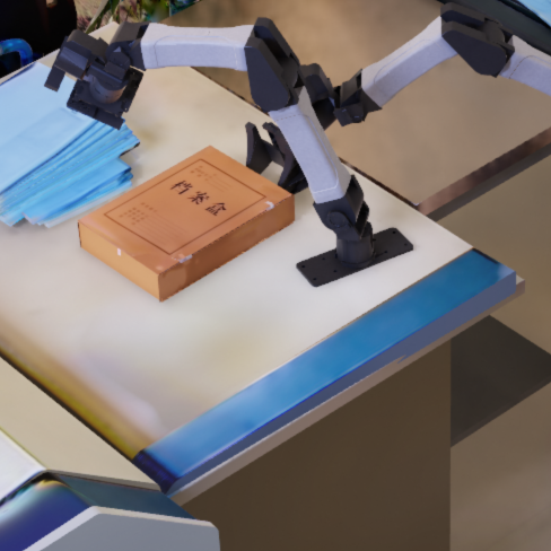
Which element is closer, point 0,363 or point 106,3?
point 0,363

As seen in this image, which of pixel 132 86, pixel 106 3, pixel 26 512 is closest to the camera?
pixel 26 512

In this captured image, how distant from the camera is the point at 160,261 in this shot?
3.77 m

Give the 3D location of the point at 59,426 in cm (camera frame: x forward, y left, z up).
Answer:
(338.5, 32.8, -22.9)

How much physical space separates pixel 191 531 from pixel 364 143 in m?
1.10

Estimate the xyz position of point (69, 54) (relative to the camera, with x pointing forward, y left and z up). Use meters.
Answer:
(3.691, 0.340, 0.364)

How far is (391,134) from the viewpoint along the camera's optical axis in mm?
4127

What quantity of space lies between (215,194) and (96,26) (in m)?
0.93

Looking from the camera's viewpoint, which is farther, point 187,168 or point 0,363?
point 187,168

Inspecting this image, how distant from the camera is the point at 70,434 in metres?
3.37

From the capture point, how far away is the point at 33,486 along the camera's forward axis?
3.13m

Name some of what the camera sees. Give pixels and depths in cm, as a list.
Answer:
- blue paper sheet (57, 187): 398.9 cm
- brown cardboard file box (138, 217): 386.4 cm

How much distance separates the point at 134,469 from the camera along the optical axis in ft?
11.03

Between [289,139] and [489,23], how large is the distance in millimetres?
462

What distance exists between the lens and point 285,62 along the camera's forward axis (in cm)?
364.0

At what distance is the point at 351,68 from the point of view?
430.6 centimetres

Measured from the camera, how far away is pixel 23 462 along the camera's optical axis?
316.9cm

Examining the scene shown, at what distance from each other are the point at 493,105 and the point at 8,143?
91.0 cm
